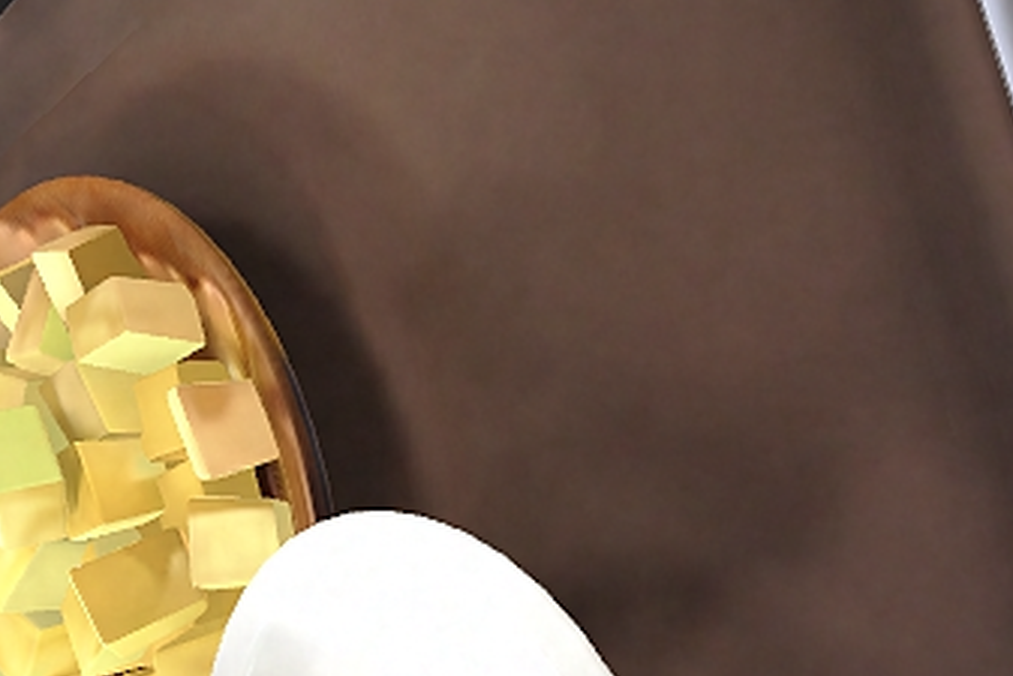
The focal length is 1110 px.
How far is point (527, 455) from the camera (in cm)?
22.1
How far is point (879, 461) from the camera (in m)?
0.177
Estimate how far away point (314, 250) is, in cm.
25.6
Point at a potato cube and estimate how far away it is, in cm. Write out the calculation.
Pixel: (136, 322)
Edge pixels: (66, 318), (203, 333)
Size in pixels = sqrt((203 - 66)^2 + (333 - 318)^2) = 138 px
Actual size ≈ 3.0 cm
Distance from the camera = focal length * actual size / size in pixels = 1110 * 3.0 / 138 = 24.1 cm
